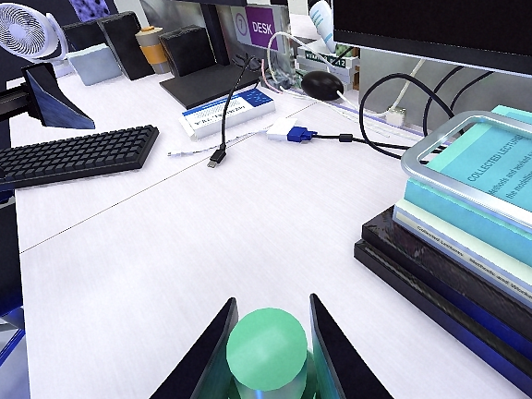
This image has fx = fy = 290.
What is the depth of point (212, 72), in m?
0.86
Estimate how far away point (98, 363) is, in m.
0.28
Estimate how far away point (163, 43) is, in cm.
83.3
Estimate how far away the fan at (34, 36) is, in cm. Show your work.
True size ≈ 18.9 cm
Endpoints: (23, 58), (47, 13)
Apparent size = √((47 − 23)² + (58 − 13)²) = 51 px
Distance from the camera = focal length × true size / apparent size = 290 × 18.9 / 51 = 107.5 cm
